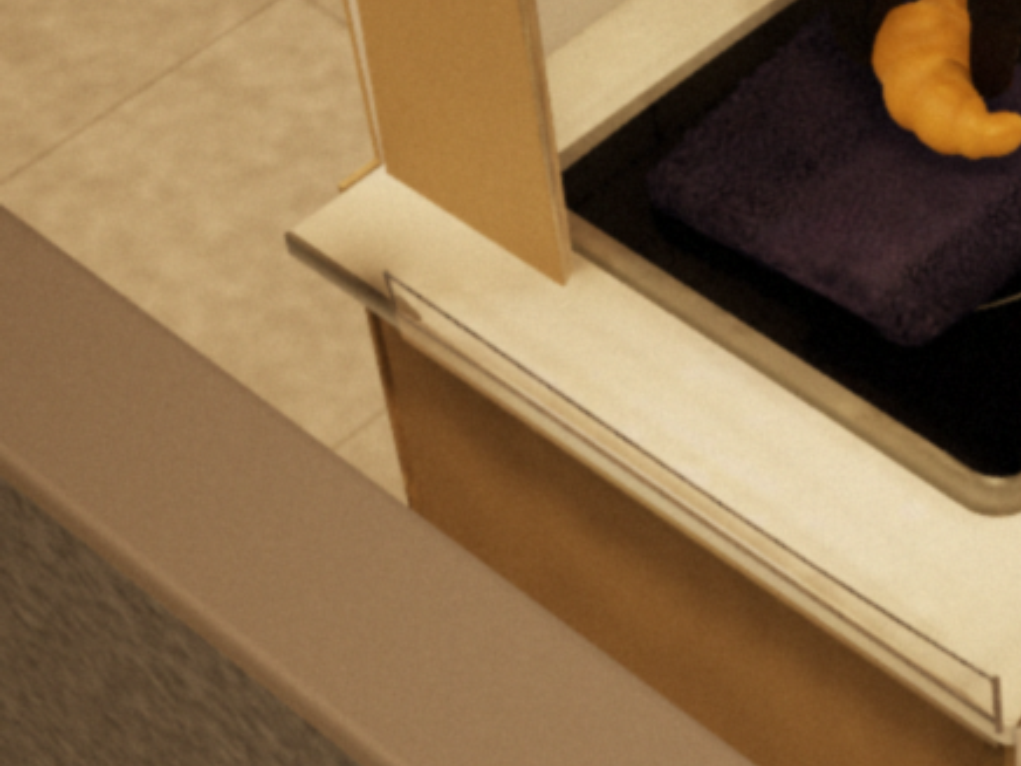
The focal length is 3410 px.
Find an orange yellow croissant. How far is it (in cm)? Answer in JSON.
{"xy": [909, 73], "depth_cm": 94.3}
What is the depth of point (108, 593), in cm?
65.0
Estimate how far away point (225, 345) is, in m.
1.899
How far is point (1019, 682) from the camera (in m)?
0.871
